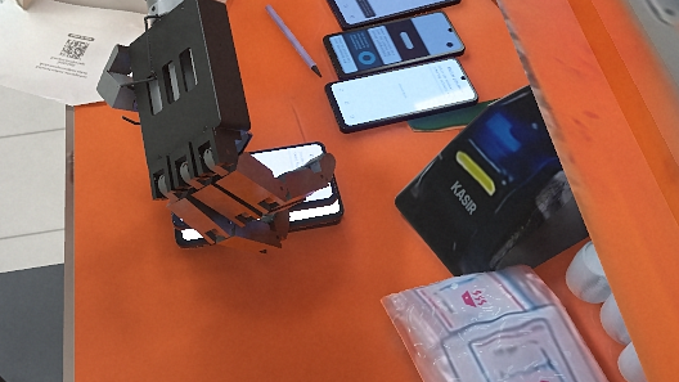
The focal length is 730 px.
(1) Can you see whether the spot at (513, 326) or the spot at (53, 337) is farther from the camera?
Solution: spot at (53, 337)
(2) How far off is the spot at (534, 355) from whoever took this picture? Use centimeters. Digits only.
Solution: 62.7
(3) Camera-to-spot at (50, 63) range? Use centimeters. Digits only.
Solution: 86.9
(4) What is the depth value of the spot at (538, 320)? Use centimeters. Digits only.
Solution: 64.8
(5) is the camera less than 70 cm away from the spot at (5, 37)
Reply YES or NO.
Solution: NO
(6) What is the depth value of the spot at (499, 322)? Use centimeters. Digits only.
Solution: 64.3
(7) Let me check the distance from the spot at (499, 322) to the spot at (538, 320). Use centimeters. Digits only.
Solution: 3.5
